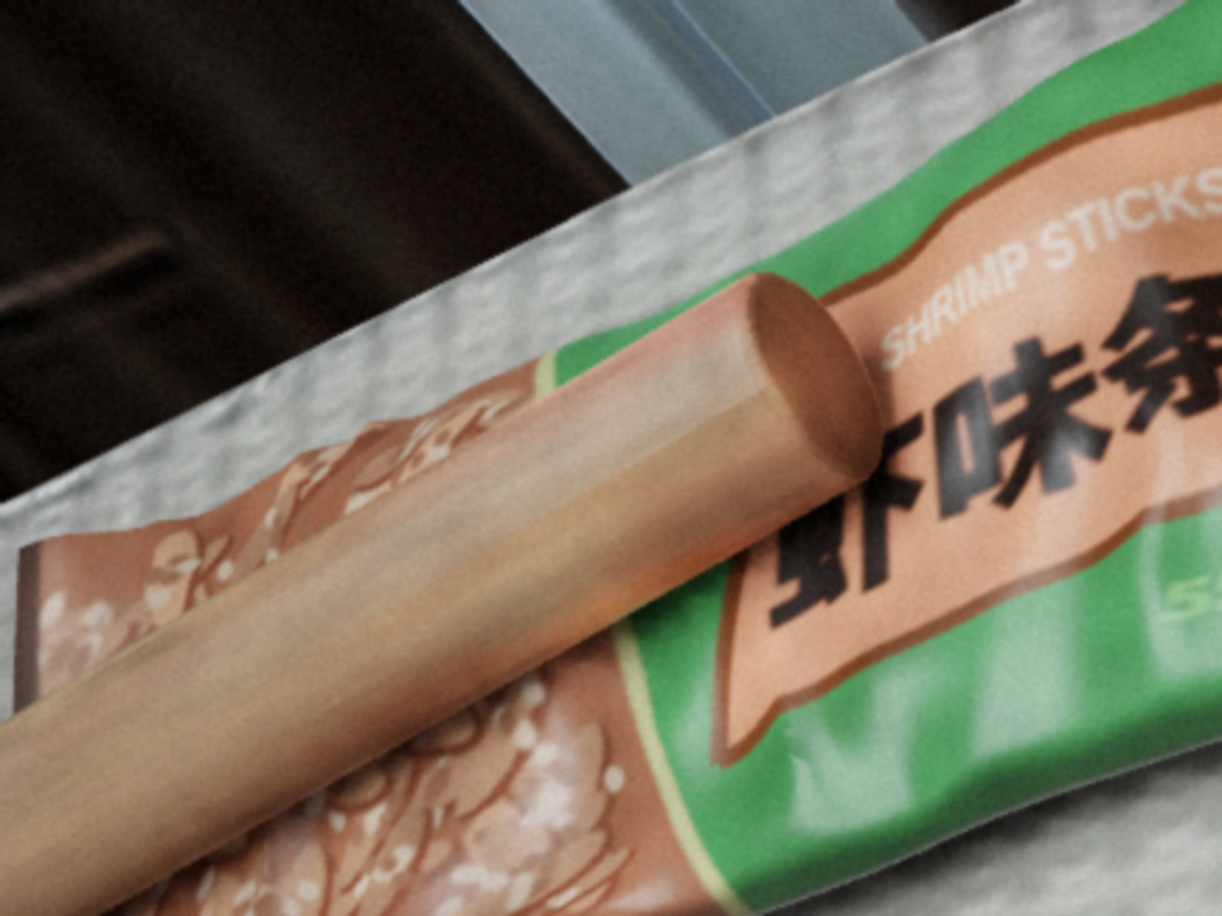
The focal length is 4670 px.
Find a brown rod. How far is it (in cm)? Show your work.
Position in the image: (108, 816)
Edge pixels: (345, 514), (457, 710)
Span in pixels = sqrt((457 - 345)^2 + (710 - 514)^2) = 226 px
Actual span ≈ 2.5 cm
Distance = focal length * actual span / span in pixels = 4670 * 2.5 / 226 = 51.7 cm
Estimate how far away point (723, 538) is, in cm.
49.4
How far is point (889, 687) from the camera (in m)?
0.484
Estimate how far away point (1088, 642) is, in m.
0.474
